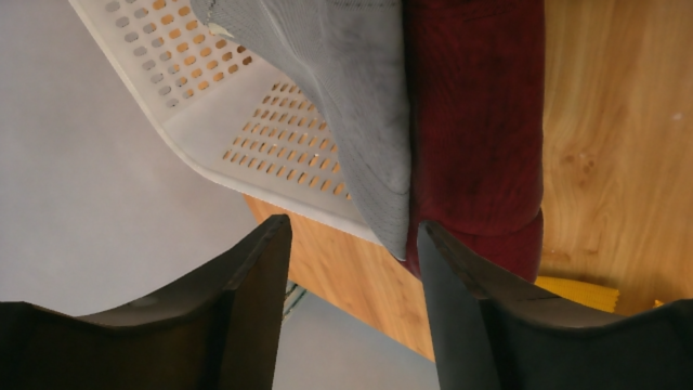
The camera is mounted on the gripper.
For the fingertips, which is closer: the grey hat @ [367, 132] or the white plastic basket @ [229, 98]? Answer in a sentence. Looking at the grey hat @ [367, 132] and the white plastic basket @ [229, 98], the one closer to the robot's fingers is the grey hat.
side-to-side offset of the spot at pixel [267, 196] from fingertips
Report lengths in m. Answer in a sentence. Centering the tool tip on the spot at pixel [267, 196] calls for a sideways translation of 0.055 m to the left.
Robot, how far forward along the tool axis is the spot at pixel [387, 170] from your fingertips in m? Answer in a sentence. Along the gripper's pointing direction, the spot at pixel [387, 170] lies ahead of the fingertips by 0.024 m.
